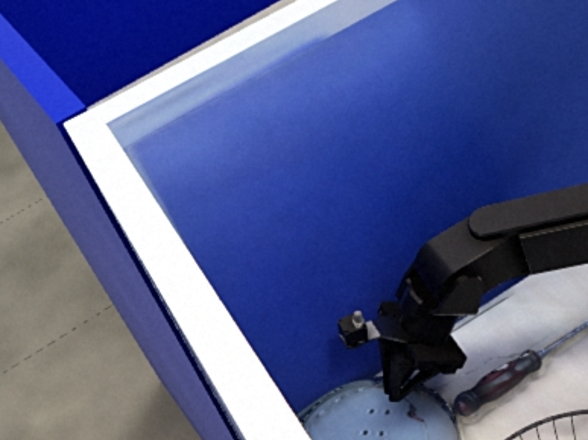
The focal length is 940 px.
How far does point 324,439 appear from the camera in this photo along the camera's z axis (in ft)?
3.617

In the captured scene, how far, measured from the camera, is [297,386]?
1.093m

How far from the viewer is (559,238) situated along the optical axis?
0.939 m

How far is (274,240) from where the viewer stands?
0.963m

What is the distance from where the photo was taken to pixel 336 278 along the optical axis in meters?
1.034

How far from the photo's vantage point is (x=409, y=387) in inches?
41.69

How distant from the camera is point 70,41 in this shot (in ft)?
5.640

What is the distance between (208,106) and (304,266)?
232 mm

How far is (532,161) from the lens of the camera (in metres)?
1.093

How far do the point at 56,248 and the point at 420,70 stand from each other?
6.506 ft

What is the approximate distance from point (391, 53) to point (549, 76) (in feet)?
0.731

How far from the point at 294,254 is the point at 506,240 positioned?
22.0cm

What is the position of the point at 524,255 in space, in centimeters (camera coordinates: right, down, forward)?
(24.5, 3.8, 98.7)

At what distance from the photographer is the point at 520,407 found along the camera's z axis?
106.3 cm

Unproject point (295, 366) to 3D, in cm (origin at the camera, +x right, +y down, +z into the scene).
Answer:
(0.2, 16.8, 107.4)

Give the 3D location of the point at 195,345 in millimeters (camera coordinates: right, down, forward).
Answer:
(-61, 78, 589)

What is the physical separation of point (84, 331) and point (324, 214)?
1.611 metres
